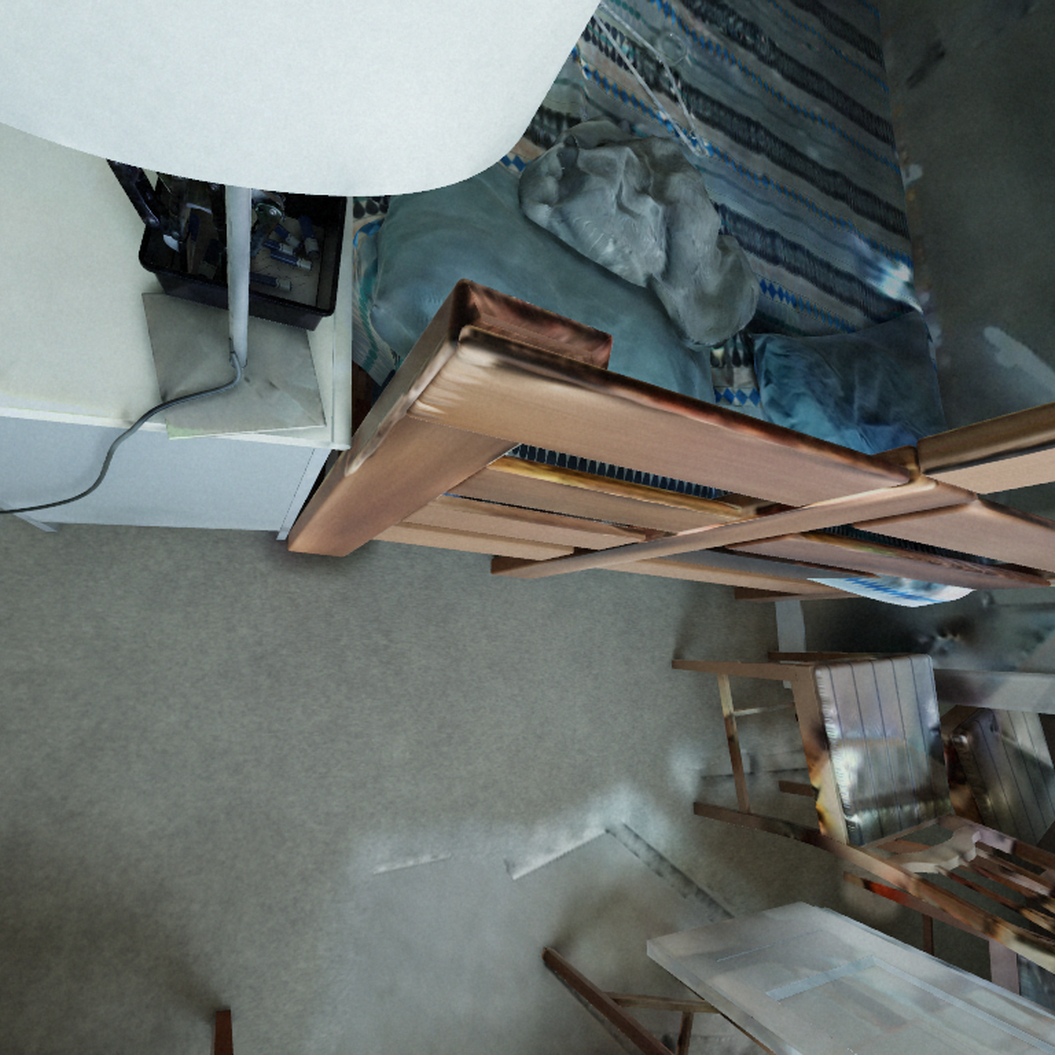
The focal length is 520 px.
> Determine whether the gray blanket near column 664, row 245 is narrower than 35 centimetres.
yes
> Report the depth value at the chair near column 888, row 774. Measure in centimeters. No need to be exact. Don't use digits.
one hundred twenty-four centimetres
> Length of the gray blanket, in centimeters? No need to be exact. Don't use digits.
forty-one centimetres
